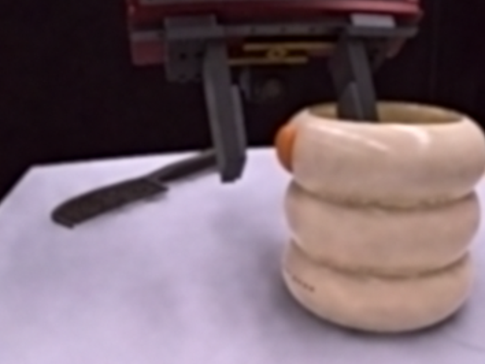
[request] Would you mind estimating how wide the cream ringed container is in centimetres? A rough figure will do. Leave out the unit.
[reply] 9
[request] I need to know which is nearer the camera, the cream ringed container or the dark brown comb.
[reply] cream ringed container
